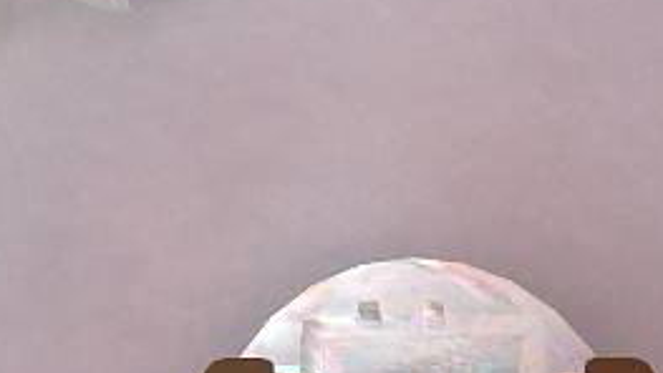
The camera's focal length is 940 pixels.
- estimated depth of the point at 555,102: 10.0cm
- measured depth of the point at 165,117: 10.4cm
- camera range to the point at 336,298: 7.7cm
